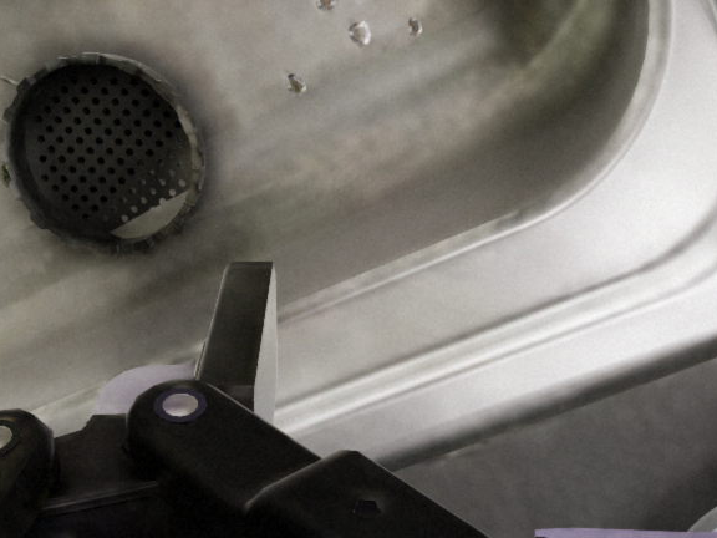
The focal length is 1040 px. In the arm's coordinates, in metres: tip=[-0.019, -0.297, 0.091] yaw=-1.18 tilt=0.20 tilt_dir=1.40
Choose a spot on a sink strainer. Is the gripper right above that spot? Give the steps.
Sink strainer: pixel (72, 168)
Spot straight below the gripper: (534, 97)
Offset right in the picture ~ -0.167 m
Offset up in the picture ~ -0.035 m
Picture right, in the arm's axes = (cos(yaw), sin(yaw)) = (cos(-1.18), sin(-1.18)) = (0.381, -0.925)
Picture up, in the arm's axes = (-sin(yaw), cos(yaw)) = (0.925, 0.381)
Move = offset right * picture right + offset up * picture up = -0.167 * (0.381, -0.925) + (-0.035) * (0.925, 0.381) = (-0.096, 0.141) m
Target = tip + move = (-0.019, -0.297) + (-0.096, 0.141) = (-0.115, -0.156) m
Length of the move = sqrt((-0.096)**2 + 0.141**2) = 0.171 m
Lined up (within 0.02 m)? 0.171 >= 0.02, so no
